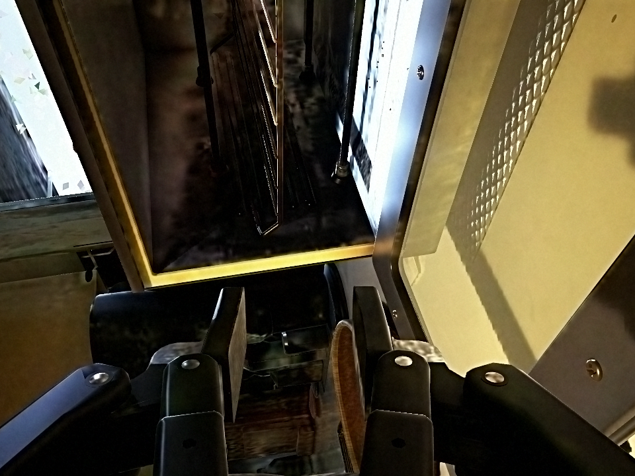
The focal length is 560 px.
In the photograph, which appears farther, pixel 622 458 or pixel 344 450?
pixel 344 450

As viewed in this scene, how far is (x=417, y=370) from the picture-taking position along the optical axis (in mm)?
122

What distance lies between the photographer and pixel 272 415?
5.702 feet

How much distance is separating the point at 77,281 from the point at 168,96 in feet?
2.113

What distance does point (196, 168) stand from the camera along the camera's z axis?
0.458 m

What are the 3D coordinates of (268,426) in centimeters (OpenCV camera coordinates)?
(-15.0, 58.1, 173.3)

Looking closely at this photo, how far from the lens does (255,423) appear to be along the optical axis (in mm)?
1728

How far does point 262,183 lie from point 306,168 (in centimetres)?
3.9

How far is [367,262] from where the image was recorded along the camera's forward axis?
2.505 feet

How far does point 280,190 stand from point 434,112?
4.91 inches

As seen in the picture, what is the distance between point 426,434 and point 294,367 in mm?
1252

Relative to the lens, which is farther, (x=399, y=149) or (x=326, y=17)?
(x=326, y=17)

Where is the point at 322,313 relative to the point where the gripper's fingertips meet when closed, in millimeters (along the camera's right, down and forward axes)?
(14, 117, 871)

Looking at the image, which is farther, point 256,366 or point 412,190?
point 256,366

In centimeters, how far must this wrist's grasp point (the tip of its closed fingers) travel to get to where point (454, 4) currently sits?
15.3

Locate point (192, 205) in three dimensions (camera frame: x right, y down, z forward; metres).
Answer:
(-0.097, -0.025, 0.433)

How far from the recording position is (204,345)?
137 millimetres

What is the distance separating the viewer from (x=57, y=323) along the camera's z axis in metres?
0.984

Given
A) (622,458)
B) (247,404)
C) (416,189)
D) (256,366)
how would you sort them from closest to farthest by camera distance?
(622,458), (416,189), (256,366), (247,404)

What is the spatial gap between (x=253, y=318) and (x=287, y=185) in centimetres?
54.4

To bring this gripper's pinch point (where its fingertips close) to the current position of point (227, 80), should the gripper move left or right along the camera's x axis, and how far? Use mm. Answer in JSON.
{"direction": "left", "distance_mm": 80}

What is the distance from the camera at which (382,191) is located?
0.382m

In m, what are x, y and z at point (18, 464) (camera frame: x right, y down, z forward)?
(-0.052, 0.040, 0.098)

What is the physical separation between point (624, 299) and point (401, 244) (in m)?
0.203

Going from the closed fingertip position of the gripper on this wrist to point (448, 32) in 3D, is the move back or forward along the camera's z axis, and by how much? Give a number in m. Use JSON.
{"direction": "forward", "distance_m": 0.077}

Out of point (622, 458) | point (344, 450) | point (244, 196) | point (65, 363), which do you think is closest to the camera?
point (622, 458)

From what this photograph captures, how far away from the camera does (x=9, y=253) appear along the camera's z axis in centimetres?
98.3
